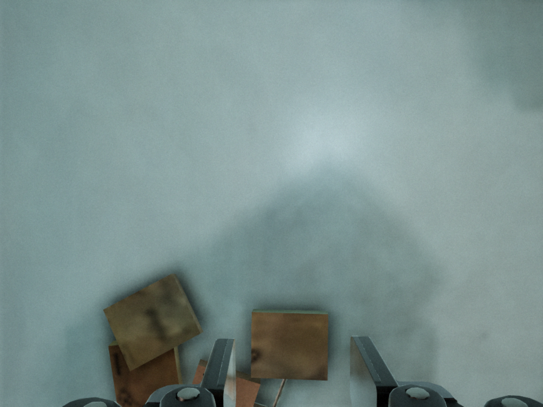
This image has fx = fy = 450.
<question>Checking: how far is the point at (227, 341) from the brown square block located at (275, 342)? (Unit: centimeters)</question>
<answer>The distance is about 3.2 cm.</answer>
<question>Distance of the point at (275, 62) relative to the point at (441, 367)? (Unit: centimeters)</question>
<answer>Around 13.2 cm.</answer>
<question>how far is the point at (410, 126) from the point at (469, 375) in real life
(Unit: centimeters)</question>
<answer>Just about 9.9 cm.</answer>
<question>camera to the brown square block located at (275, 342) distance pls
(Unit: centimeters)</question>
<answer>Around 16.3 cm.</answer>
